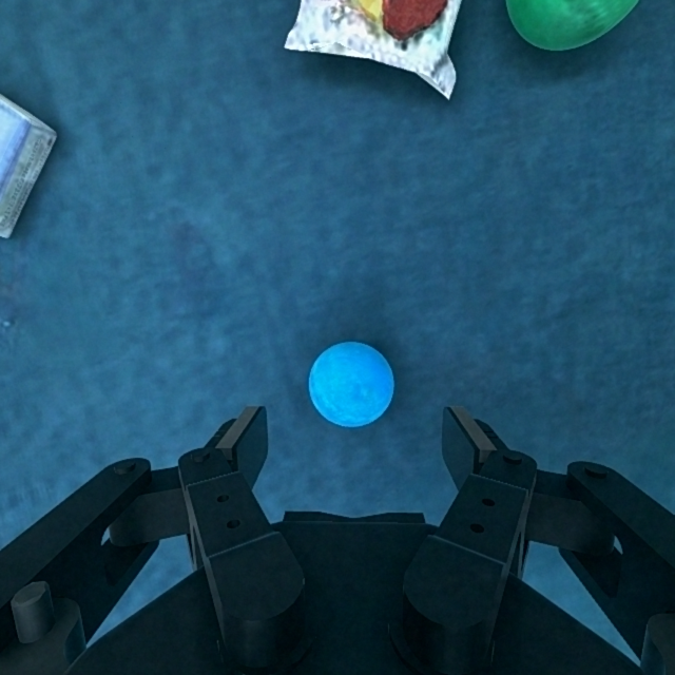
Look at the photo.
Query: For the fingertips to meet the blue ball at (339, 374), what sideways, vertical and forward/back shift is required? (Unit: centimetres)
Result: Left: 0.8 centimeters / up: 0.6 centimeters / forward: 5.3 centimeters.
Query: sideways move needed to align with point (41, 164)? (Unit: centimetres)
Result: Left: 19.0 centimeters.
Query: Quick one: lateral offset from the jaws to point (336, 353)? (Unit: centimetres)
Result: Left: 1.0 centimeters.
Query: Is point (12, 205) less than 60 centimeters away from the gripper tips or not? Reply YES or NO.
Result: YES.
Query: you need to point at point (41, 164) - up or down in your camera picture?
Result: Up.
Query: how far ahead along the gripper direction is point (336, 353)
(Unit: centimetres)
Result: 6.3 centimeters.
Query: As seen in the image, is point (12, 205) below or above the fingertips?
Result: Above.
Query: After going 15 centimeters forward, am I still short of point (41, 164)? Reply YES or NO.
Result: NO.
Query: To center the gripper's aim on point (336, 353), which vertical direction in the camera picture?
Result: Up.
